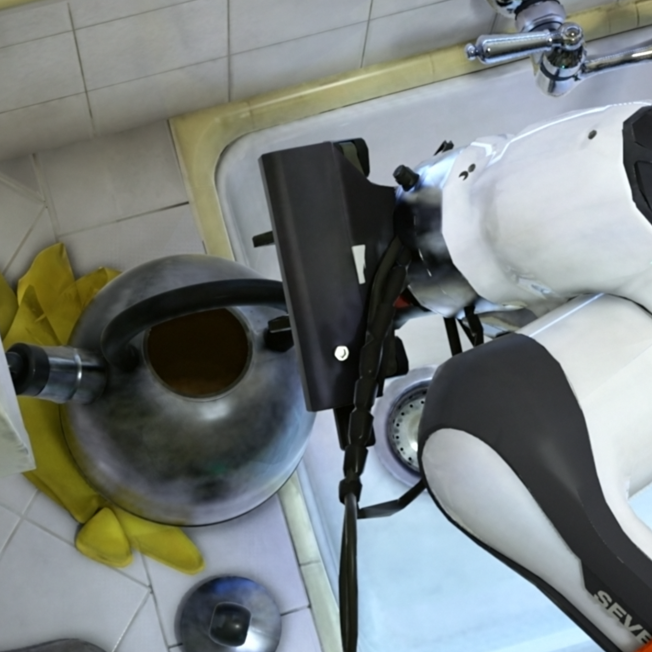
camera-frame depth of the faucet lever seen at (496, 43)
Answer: 1.28 metres
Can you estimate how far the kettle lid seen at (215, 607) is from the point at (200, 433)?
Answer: 0.14 metres
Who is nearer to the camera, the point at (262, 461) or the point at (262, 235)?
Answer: the point at (262, 235)
